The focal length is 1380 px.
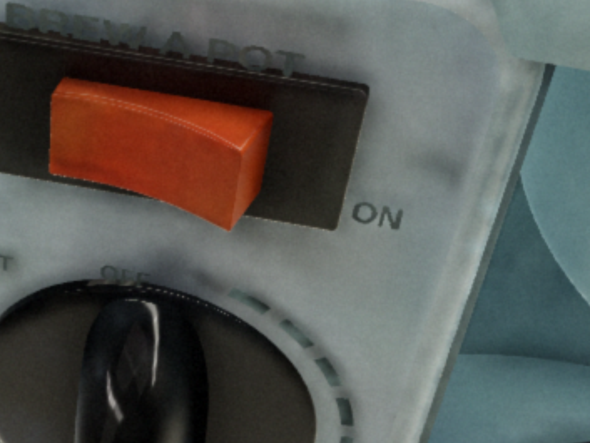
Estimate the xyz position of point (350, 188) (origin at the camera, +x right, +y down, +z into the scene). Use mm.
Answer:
(5, -3, 121)

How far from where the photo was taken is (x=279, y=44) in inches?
4.43

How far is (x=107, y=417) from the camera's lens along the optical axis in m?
0.127

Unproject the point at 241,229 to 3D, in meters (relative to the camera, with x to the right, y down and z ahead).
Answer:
(-0.005, 0.001, 0.126)

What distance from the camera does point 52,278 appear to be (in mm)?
134

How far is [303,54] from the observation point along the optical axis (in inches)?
4.44

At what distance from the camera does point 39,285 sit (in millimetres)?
134

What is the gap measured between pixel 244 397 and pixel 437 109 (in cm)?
4.0

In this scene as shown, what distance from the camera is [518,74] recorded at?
11.2 cm

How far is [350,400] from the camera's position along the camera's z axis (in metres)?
0.140

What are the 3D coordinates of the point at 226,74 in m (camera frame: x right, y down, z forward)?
(-0.006, -0.012, 0.113)

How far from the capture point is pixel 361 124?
115mm

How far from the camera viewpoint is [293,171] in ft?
0.391
